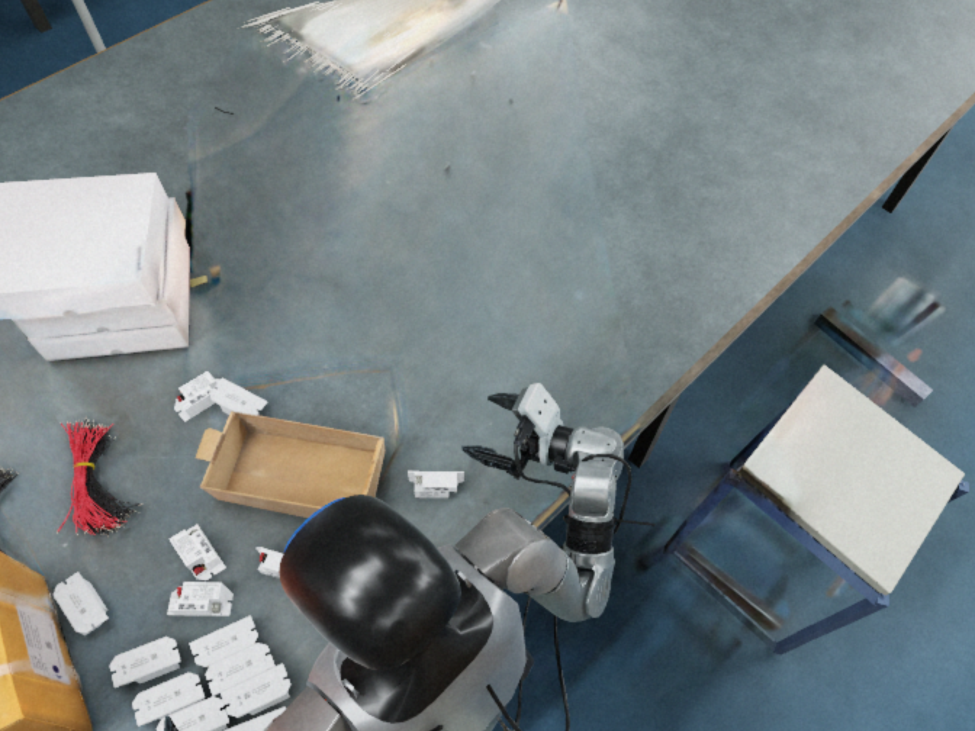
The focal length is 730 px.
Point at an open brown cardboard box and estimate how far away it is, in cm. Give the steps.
Location: (272, 448)
Edges: (197, 451), (378, 483)
Apparent span = sqrt((378 - 197)**2 + (483 - 451)**2) = 184 px
Real span ~ 26.0 cm
Depth = focal length * real span / apparent span = 730 * 26.0 / 184 = 103.2 cm
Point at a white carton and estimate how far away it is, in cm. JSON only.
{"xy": [25, 242], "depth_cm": 105.2}
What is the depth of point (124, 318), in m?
1.10
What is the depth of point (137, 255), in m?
1.06
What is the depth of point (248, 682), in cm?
95.1
